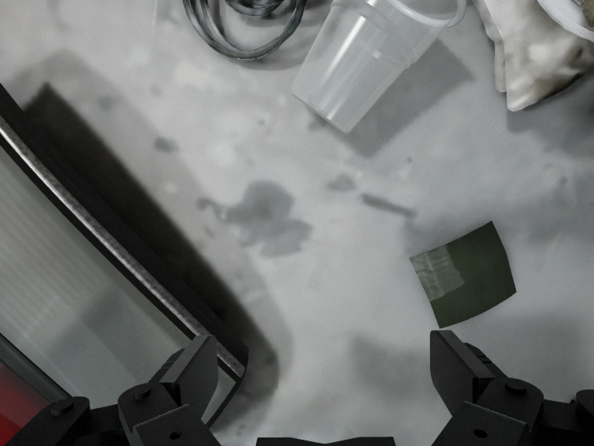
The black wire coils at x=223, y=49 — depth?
241 millimetres.
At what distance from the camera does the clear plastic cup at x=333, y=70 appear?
204 millimetres.
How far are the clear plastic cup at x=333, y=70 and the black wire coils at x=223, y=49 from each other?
87 millimetres.
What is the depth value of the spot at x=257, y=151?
262 millimetres.
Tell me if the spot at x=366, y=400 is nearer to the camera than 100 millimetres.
No.
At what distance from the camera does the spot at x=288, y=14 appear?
248 millimetres.
